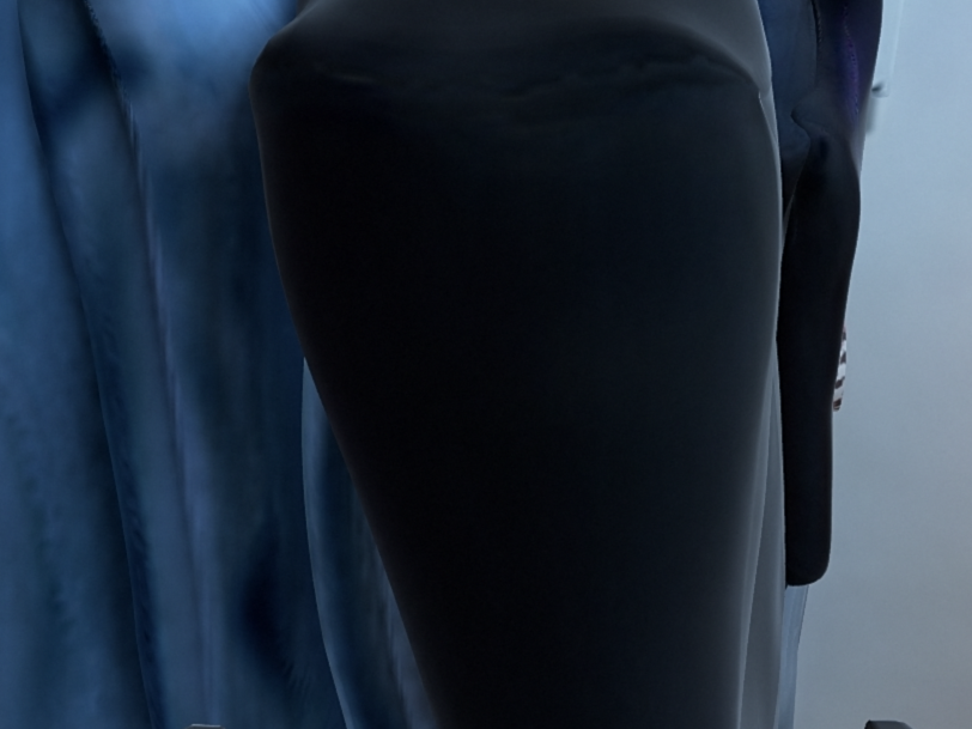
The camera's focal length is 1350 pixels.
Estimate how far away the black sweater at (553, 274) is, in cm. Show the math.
Actual span ~ 4.5 cm
Edge pixels: (291, 314), (781, 240)
Apparent span = sqrt((781 - 291)**2 + (314 - 240)**2) = 496 px
Depth = focal length * actual span / apparent span = 1350 * 4.5 / 496 = 12.2 cm
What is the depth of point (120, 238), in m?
0.15
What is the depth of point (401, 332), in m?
0.11
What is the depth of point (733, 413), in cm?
12.7
